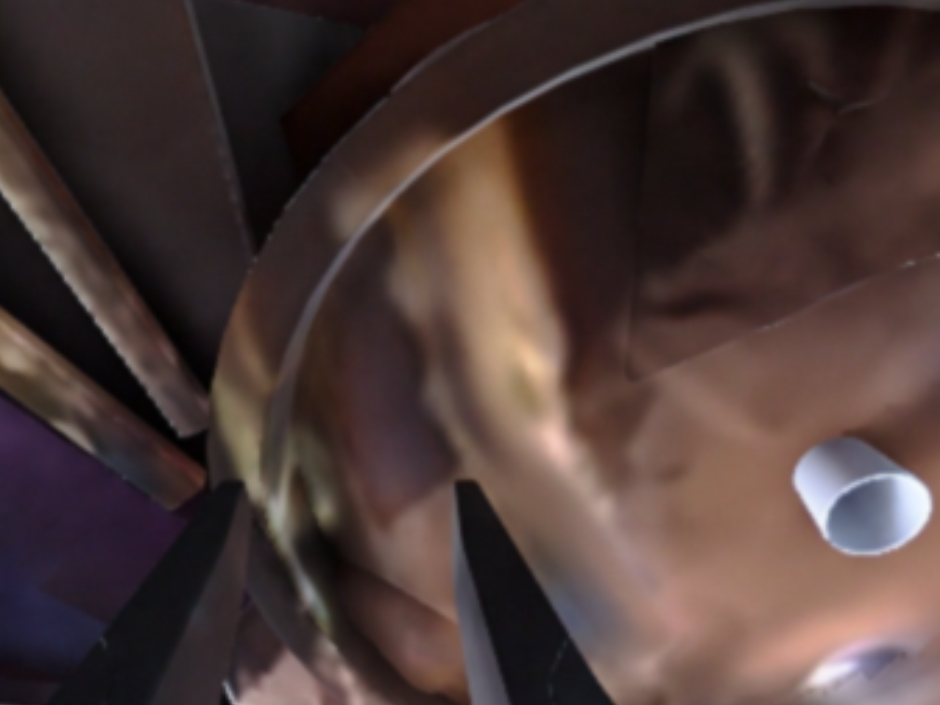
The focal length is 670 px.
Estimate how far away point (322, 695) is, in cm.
19.1
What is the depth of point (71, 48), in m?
0.172
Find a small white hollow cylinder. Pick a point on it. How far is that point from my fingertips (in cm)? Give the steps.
Where the fingertips would meet: at (350, 497), depth ≈ 12.3 cm
Small white hollow cylinder: at (843, 502), depth ≈ 16.2 cm
Ahead = object depth - fingertip depth = 16.2 - 12.3 = 3.9 cm
Right of the fingertips ≈ 11.6 cm
Down from the fingertips ≈ 0.8 cm
Distance = √(ahead² + right² + down²) = √(3.9² + 11.6² + 0.8²) = 12.3 cm
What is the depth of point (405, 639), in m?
0.188
